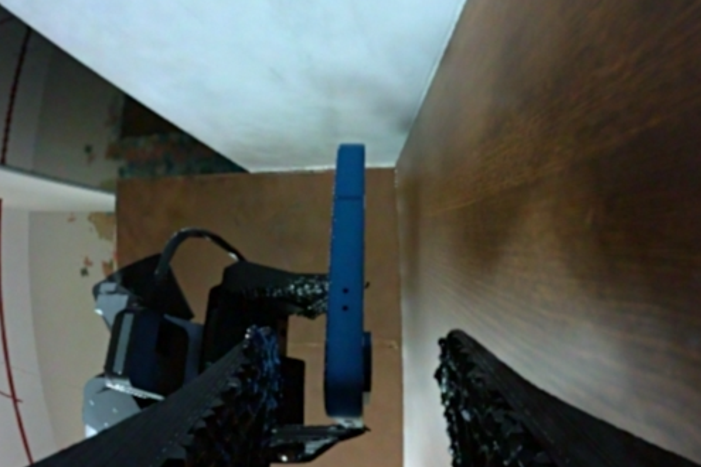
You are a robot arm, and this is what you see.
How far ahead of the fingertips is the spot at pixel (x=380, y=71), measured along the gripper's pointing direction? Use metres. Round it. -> The spot at pixel (x=380, y=71): 0.34 m.
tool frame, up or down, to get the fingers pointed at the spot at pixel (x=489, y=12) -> To aim directly at the spot at pixel (x=489, y=12), the end effector must shift, in its own frame, up.
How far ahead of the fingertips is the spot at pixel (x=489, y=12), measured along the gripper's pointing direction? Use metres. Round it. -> The spot at pixel (x=489, y=12): 0.17 m.
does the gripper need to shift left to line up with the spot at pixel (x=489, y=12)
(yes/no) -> No.
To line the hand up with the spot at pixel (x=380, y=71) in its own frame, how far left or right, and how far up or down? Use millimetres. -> In the gripper's own frame, pointing the fingers straight at the spot at pixel (x=380, y=71) calls for a shift of 19 mm to the right and 45 mm up.
